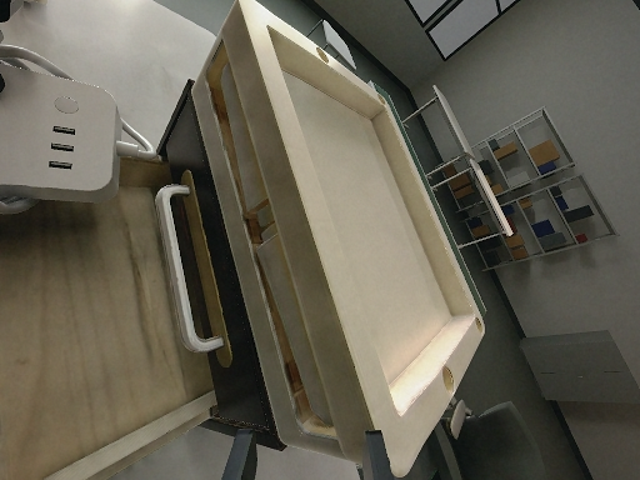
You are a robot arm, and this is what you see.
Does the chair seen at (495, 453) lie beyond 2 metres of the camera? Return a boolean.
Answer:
false
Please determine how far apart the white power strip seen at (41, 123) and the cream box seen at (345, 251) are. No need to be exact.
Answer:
0.24 metres
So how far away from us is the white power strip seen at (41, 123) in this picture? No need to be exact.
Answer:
0.18 metres
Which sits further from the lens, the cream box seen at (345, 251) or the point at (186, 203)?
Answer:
the point at (186, 203)
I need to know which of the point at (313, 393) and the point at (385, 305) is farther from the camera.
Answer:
the point at (385, 305)
